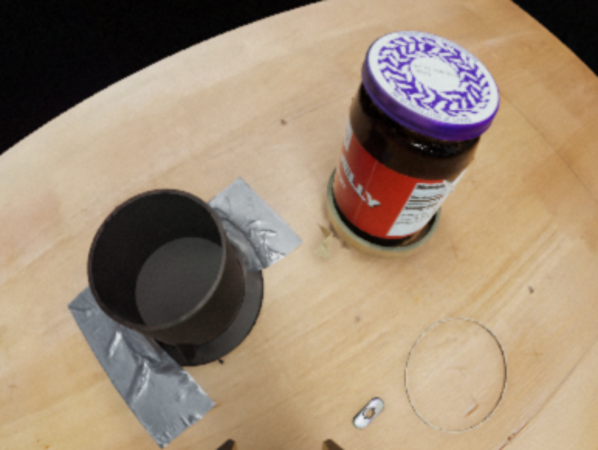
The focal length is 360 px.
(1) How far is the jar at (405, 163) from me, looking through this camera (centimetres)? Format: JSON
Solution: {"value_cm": 15.5}
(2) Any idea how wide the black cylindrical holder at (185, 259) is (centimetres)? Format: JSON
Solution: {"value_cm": 7.1}
